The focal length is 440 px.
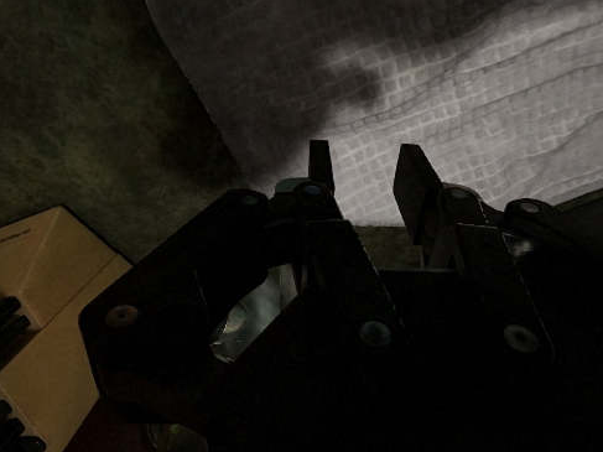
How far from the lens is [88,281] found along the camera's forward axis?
1.479 ft

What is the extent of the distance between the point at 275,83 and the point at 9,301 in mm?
288

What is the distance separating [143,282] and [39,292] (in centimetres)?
36.8

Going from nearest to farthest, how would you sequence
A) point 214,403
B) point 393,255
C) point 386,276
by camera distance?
point 214,403 < point 386,276 < point 393,255

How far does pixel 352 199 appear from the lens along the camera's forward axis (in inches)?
17.08

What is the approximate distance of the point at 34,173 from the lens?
1.386ft

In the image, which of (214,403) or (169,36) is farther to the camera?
(169,36)

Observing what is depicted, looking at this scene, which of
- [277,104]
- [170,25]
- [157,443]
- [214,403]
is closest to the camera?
[214,403]

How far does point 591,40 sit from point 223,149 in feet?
1.041

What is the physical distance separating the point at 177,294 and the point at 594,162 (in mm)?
476

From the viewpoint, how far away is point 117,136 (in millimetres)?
395

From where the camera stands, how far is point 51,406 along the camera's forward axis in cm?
37.0

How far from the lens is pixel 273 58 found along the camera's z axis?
34.0cm

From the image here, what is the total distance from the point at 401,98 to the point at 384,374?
321mm

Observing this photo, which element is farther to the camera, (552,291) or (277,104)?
(277,104)

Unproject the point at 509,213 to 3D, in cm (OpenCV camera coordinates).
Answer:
(5.8, -0.4, 12.2)

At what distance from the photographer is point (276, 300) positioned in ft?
1.386

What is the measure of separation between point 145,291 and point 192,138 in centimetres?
33.5

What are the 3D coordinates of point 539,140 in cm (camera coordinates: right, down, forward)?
(22.3, -8.1, 40.9)

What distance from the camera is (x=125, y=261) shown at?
51.2 cm

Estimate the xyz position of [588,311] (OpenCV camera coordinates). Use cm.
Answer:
(7.5, 2.2, 11.6)

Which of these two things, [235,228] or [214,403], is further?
[235,228]

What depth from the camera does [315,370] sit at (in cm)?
7.6
